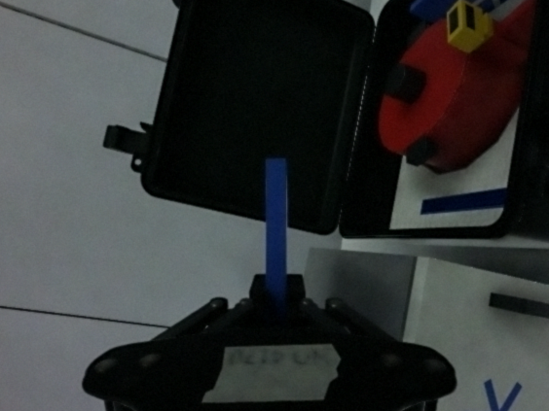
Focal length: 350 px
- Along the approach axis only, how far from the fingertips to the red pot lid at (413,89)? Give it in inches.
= 7.3
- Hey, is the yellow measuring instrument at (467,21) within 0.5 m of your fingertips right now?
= yes
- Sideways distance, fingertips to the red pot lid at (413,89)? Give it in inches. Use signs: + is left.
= -4.4
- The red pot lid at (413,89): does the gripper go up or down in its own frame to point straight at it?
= up
